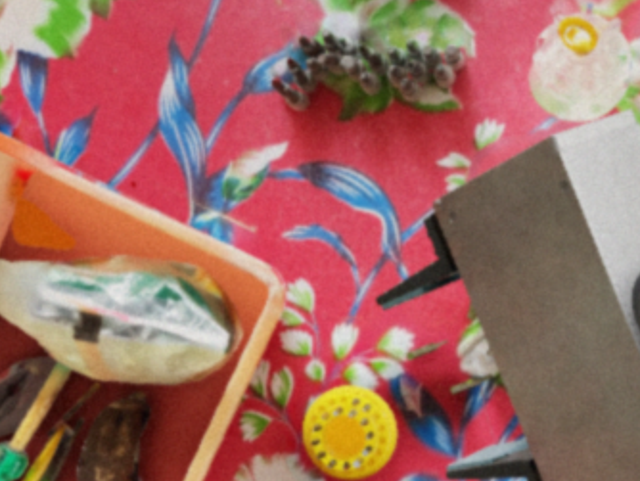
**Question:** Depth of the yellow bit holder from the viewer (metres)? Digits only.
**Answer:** 0.671

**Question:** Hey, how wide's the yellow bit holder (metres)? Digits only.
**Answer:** 0.055

